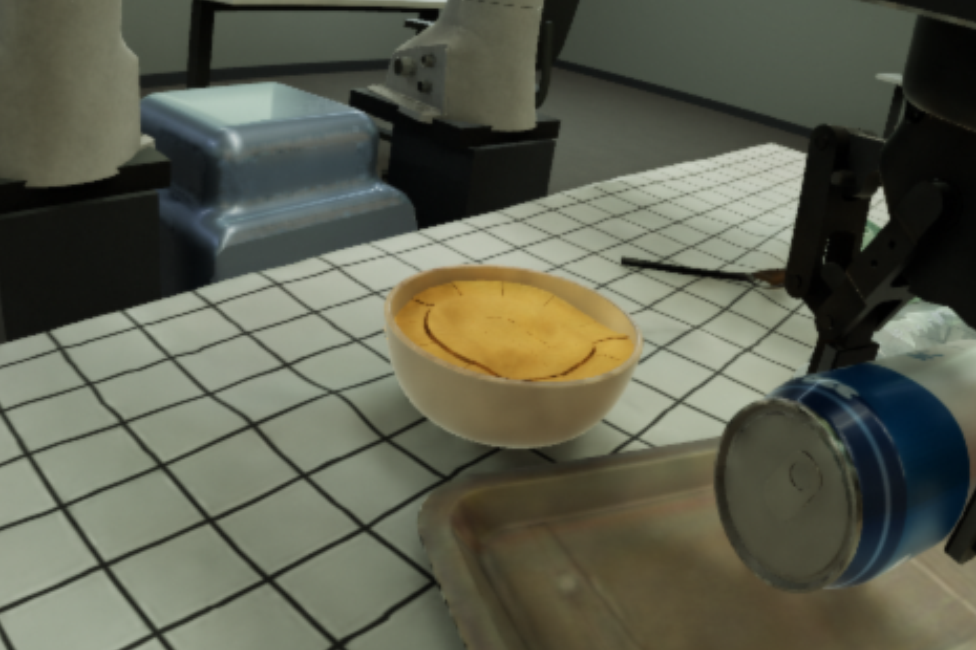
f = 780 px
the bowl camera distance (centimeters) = 30.7
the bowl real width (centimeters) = 10.4
